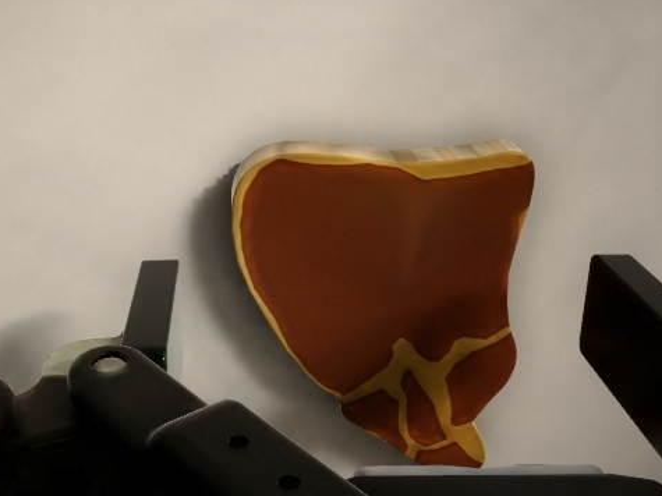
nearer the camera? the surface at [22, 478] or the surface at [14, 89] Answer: the surface at [22, 478]
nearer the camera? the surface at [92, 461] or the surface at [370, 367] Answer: the surface at [92, 461]
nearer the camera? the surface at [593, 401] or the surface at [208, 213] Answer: the surface at [208, 213]
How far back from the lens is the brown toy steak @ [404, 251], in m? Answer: approx. 0.187 meters
